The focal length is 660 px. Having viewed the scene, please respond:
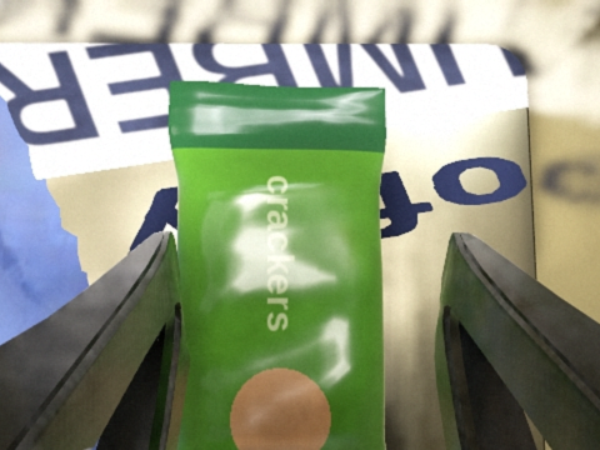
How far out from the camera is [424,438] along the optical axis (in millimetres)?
136

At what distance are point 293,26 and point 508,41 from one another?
0.05 metres

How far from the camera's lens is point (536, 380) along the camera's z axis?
0.07m

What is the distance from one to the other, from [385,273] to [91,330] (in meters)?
0.08

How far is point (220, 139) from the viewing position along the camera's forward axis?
0.13m

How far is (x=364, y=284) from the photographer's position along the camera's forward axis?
0.12 meters

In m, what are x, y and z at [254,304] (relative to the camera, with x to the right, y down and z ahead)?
(-0.008, 0.015, 0.120)

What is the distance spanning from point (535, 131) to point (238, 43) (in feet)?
0.22

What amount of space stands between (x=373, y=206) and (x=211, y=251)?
0.03m

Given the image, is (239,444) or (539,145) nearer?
(239,444)

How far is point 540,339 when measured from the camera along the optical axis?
0.233ft

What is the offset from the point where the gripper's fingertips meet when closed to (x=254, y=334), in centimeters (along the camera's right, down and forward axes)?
(-1.0, 1.3, 1.1)

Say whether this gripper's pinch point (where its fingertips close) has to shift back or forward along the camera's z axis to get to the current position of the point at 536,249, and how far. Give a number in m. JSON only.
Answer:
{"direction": "forward", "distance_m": 0.030}

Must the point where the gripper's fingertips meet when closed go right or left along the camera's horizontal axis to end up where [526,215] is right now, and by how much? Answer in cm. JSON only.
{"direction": "right", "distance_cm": 4.7}

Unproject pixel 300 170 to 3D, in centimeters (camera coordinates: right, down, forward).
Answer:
(0.0, -1.0, 12.4)

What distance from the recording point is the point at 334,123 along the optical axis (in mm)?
135

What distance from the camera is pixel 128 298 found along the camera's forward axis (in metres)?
0.08

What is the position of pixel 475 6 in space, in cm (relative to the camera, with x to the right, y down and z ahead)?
(3.3, -4.2, 12.6)

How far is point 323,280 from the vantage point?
0.398 ft

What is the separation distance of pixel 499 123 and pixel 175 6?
0.07 meters

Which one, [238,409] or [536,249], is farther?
[536,249]

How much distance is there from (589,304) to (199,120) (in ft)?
0.26

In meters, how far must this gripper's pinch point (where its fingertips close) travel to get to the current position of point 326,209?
0.02

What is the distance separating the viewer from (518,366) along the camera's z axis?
7.5 centimetres
